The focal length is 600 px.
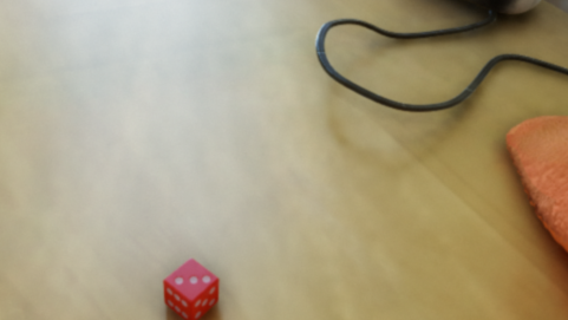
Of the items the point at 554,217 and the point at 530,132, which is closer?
the point at 554,217

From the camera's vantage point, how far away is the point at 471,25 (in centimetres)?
40.2

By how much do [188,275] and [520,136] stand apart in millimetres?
191

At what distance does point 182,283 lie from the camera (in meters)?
0.219

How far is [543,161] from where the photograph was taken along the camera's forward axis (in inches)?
11.47

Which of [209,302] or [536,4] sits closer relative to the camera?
[209,302]

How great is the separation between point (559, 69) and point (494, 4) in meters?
0.070

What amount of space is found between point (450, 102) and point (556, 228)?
0.091 meters

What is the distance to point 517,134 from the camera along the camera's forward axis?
1.036 ft

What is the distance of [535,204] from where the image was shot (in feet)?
0.926

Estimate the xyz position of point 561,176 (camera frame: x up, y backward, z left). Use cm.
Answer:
(-0.8, -27.8, -12.7)

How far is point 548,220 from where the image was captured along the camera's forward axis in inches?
10.68

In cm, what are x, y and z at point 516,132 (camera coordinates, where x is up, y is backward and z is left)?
(1.4, -31.7, -12.1)

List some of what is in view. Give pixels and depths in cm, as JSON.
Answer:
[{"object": "red dice", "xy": [200, 291], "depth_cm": 21.8}, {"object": "black cable", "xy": [332, 72], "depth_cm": 31.0}]

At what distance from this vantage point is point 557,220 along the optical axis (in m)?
0.265

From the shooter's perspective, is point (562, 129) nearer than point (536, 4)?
Yes

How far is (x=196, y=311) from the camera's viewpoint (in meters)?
0.220
